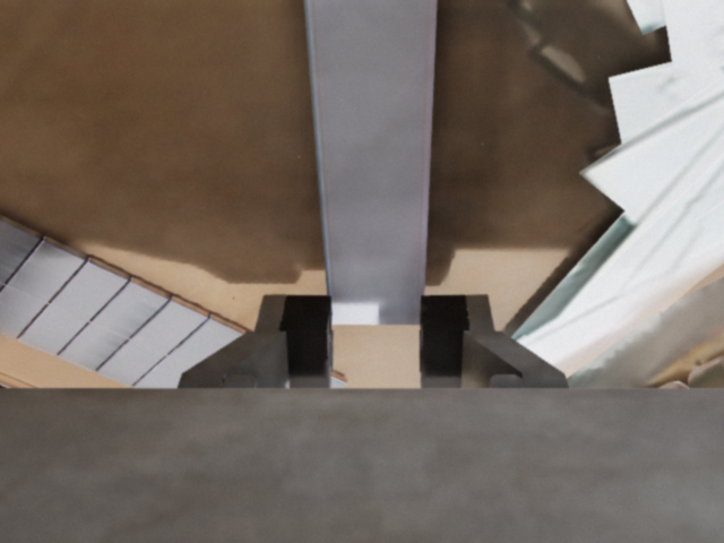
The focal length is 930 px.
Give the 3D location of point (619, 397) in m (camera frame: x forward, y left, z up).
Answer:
(0.149, -0.041, -0.020)

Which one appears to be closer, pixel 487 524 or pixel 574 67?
pixel 487 524

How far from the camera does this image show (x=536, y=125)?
181mm

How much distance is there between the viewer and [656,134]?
0.579 ft

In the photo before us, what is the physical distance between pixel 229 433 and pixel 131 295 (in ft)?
0.286

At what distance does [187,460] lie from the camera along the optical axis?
0.452 ft

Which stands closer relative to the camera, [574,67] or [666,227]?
[574,67]

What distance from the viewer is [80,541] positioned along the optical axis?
124 millimetres

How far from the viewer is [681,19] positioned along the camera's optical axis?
0.156 m

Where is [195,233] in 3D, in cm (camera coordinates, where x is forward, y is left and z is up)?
(20.8, 3.7, 0.8)

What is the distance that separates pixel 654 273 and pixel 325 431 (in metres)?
0.097

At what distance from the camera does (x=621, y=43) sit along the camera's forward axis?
0.543 ft

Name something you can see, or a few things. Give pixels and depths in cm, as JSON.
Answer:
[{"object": "grey strip", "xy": [371, 249], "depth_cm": 18.8}]

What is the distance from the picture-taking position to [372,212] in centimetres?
18.0

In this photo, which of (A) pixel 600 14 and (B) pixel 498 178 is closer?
(A) pixel 600 14

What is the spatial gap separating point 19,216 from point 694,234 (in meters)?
0.145

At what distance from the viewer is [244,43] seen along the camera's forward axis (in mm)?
169
